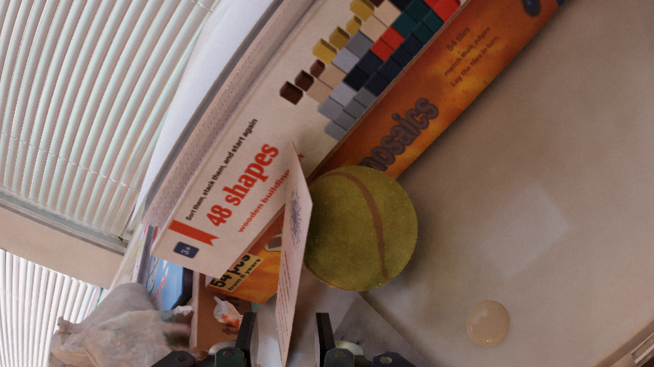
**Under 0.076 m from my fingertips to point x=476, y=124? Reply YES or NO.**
NO

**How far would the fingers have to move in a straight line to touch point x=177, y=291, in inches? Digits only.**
5.4

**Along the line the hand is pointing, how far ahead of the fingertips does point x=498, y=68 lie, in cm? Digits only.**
0.9

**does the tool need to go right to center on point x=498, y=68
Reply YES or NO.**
YES

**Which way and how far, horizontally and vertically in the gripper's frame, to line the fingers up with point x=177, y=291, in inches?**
3.7 to the left, 0.9 down

